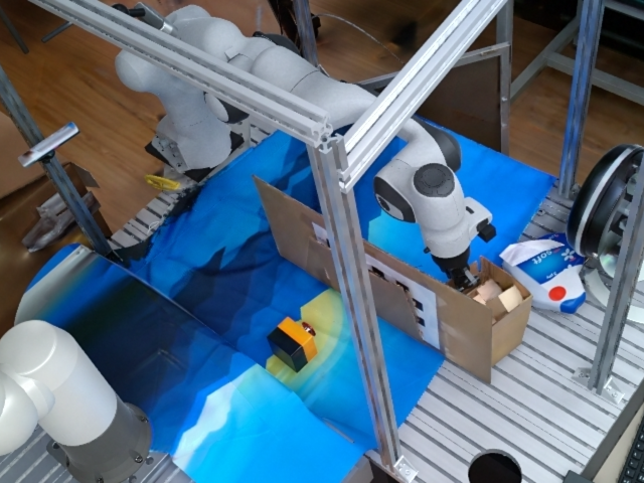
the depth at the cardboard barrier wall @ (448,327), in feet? 5.1 ft
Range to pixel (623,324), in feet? 4.6 ft
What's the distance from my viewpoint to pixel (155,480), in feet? 5.1 ft
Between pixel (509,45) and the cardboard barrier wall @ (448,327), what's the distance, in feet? 3.7 ft
